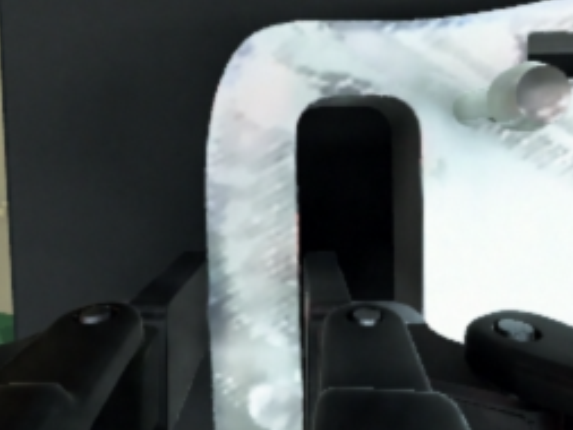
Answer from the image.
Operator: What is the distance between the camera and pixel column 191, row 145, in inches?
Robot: Estimated at 4.9 in.
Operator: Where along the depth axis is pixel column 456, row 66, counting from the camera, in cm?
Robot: It's roughly 8.3 cm from the lens.
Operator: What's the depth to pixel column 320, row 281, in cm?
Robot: Approximately 7.7 cm.
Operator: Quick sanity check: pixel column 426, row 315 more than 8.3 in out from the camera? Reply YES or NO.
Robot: NO.
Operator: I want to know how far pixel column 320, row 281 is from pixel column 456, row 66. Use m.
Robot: Approximately 0.055 m.
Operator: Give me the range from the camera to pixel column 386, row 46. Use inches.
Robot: 3.2 in or so.
